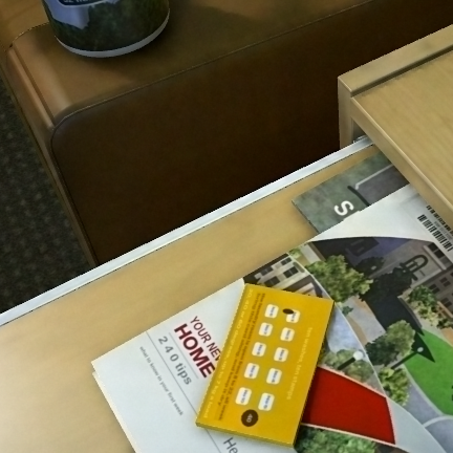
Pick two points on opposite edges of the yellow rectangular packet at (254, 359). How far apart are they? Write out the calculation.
Physical size: about 5.2 cm
Opposite edges: (222, 351), (313, 376)
Apparent size = sqrt((313 - 222)^2 + (376 - 351)^2) = 94 px
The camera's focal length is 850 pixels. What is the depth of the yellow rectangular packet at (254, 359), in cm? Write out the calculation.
Depth = focal length * physical size / apparent size = 850 * 5.2 / 94 = 47.0 cm
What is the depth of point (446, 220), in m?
0.49
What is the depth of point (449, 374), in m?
0.45
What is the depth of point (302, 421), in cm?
44.0
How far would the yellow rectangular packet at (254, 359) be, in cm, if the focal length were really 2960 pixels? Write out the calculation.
Depth = focal length * physical size / apparent size = 2960 * 5.2 / 94 = 163.7 cm
